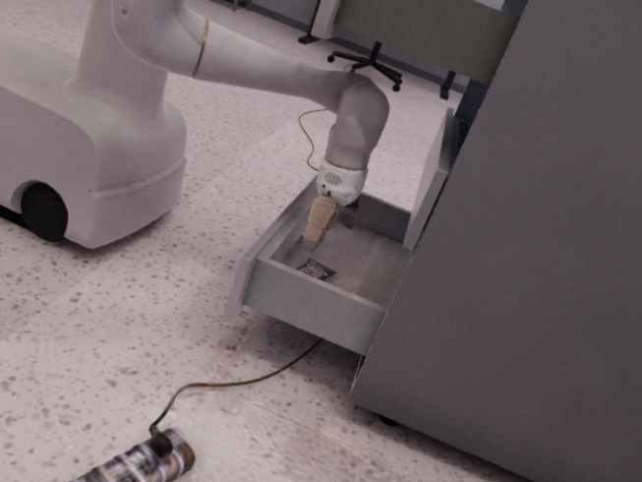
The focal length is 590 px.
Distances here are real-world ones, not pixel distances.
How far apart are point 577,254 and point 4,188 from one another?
108.2cm

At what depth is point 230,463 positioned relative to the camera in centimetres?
91.1

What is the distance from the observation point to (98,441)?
0.871 metres

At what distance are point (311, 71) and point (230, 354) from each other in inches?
21.53

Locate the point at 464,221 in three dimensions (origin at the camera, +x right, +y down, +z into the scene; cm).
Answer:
(21.3, -2.8, 87.1)

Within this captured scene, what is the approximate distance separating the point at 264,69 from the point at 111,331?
54.7 centimetres

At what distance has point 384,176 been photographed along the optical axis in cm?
247.5

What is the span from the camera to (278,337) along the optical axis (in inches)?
48.59

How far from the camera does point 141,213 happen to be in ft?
4.342

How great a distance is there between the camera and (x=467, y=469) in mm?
1070

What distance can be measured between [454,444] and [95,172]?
83.2 centimetres

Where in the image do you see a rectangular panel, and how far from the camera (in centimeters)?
(475, 39), 80.9 centimeters

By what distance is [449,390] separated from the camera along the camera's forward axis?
3.217 feet

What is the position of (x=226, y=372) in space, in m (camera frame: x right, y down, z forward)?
(-0.173, 0.240, 1.089)

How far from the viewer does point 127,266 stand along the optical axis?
4.209 ft

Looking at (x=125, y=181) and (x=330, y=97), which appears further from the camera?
(x=125, y=181)

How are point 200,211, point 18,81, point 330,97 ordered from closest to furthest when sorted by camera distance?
point 330,97 → point 18,81 → point 200,211

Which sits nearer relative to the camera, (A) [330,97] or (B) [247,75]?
(B) [247,75]
